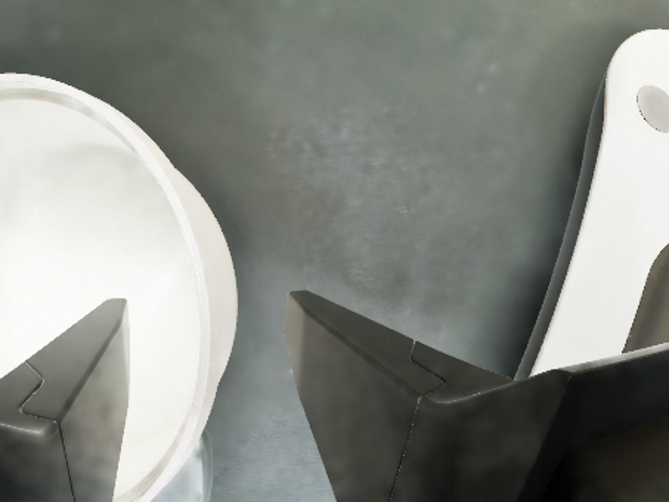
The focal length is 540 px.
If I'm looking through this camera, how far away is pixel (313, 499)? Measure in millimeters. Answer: 158
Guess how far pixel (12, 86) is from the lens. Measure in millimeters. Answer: 107
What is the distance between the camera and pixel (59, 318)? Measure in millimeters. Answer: 160
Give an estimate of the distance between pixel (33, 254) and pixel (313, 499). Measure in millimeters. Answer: 124
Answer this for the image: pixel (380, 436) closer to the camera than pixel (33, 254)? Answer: yes
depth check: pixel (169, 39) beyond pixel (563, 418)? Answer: yes
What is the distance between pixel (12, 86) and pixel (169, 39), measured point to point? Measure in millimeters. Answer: 63
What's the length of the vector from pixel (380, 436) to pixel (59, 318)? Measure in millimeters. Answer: 131
